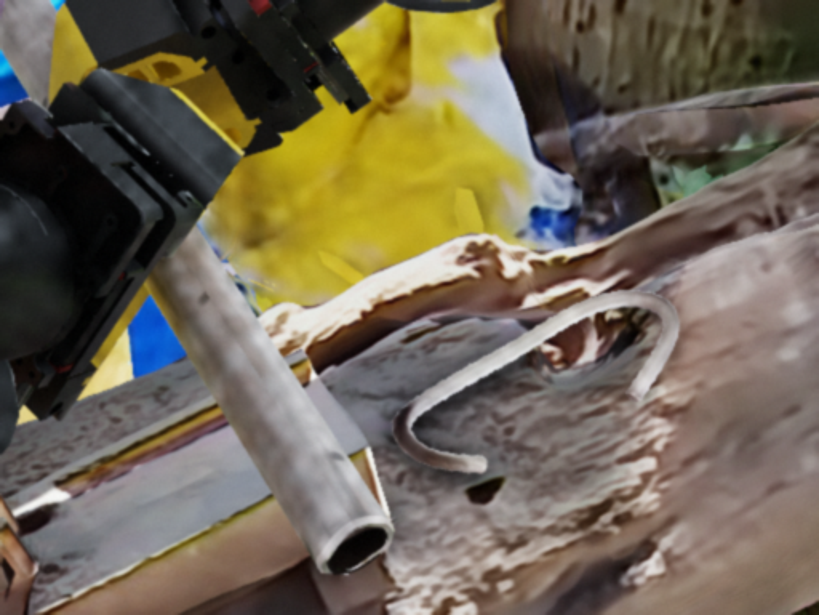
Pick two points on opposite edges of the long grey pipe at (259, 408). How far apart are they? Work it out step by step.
True size ~ 2.7 cm
Opposite edges: (232, 427), (299, 382)
Apparent size = sqrt((299 - 232)**2 + (427 - 382)**2) = 81 px
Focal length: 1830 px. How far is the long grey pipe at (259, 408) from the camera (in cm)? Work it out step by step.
Distance = focal length * true size / apparent size = 1830 * 2.7 / 81 = 61.0 cm
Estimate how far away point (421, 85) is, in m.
1.349
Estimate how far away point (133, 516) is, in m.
0.740
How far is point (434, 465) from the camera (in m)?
0.793
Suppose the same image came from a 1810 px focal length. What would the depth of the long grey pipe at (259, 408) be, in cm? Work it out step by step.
Distance = focal length * true size / apparent size = 1810 * 2.7 / 81 = 60.3 cm
